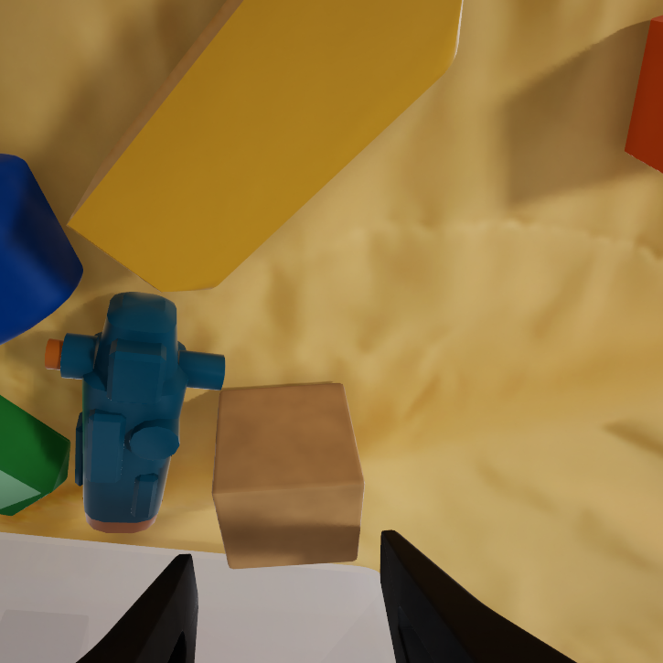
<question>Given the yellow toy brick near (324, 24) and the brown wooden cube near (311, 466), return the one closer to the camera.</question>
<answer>The yellow toy brick.</answer>
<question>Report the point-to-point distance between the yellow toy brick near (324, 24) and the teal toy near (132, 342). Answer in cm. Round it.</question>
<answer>6cm.</answer>
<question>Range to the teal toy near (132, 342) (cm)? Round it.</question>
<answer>9cm.</answer>
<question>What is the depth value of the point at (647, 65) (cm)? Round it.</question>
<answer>8cm.</answer>
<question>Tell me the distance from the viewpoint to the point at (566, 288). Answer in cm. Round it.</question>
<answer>11cm.</answer>
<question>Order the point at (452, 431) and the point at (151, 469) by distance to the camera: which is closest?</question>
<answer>The point at (151, 469).</answer>
